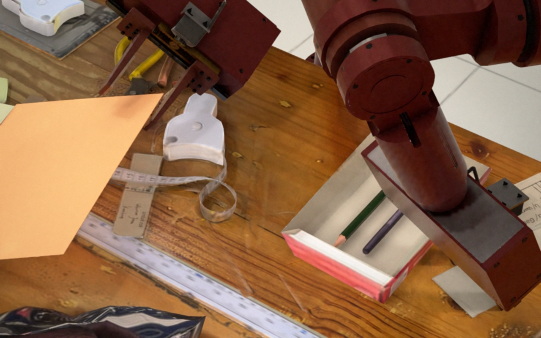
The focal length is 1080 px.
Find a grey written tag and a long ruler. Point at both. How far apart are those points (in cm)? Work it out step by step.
Grey written tag: at (142, 199), depth ≈ 94.6 cm
Long ruler: at (138, 258), depth ≈ 89.2 cm
Difference in the image plane ≈ 4.7 cm
Depth difference = 94.6 − 89.2 = 5.4 cm
Straight-line distance = √(difference in the image plane² + depth difference²) = √(4.7² + 5.4²) = 7.2 cm
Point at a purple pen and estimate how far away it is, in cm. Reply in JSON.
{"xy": [373, 241], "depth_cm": 91.1}
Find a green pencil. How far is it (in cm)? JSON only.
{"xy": [361, 217], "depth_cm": 93.2}
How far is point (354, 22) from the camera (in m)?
0.65
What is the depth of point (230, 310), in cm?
85.5
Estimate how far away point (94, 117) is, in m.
0.95
